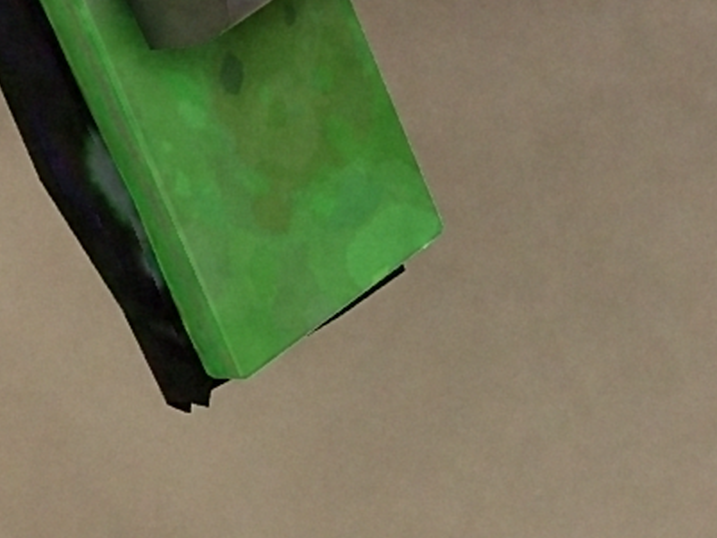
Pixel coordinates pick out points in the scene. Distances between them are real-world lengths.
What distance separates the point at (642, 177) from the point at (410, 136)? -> Somewhere around 27 millimetres.
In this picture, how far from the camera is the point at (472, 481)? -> The depth is 440 millimetres.
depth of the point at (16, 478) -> Maybe 440 millimetres.
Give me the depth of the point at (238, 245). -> It's 292 millimetres away.
